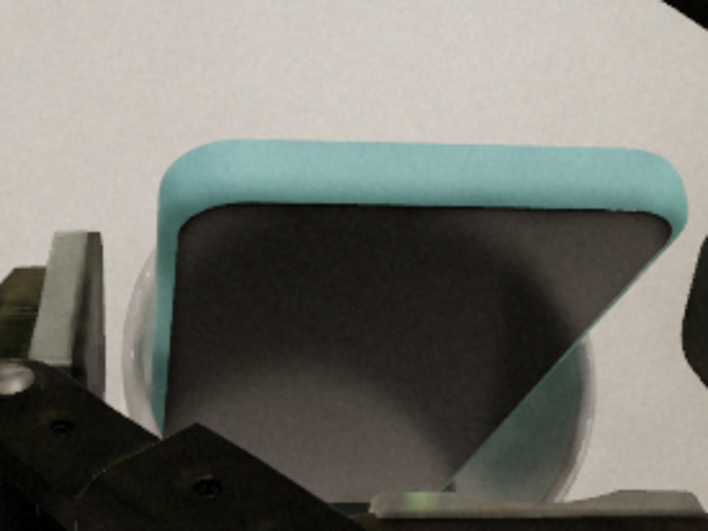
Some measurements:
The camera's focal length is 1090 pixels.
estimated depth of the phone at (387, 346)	18 centimetres
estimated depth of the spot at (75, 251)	14 centimetres
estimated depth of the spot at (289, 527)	9 centimetres
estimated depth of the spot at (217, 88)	33 centimetres
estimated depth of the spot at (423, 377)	19 centimetres
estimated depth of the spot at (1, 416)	10 centimetres
